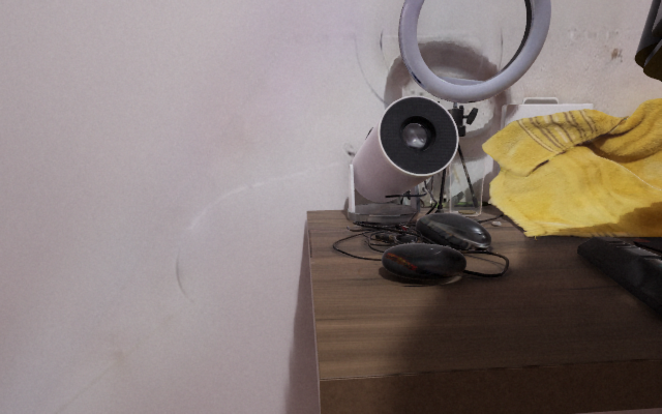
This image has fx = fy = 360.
The black wired mouse seen at (x=449, y=227) sits 0.392 m from the camera.
The actual distance between the black remote seen at (x=609, y=254) and the white projector seen at (x=417, y=125) is close to 0.228 m.
In this image, the depth of point (x=358, y=272) is roughly 0.332 m.
The distance between the camera and the black remote seen at (x=609, y=254) comes out to 0.320 m.
In this photo, of point (x=389, y=274) and the clear container seen at (x=469, y=174), the one closer to the camera is point (x=389, y=274).
The estimated depth of the ring light seen at (x=440, y=87) from the camera is 0.560 m.
The distance between the lens and point (x=321, y=248) is 0.409 m.
The estimated depth of the white projector seen at (x=417, y=125) from the camera is 0.431 m.
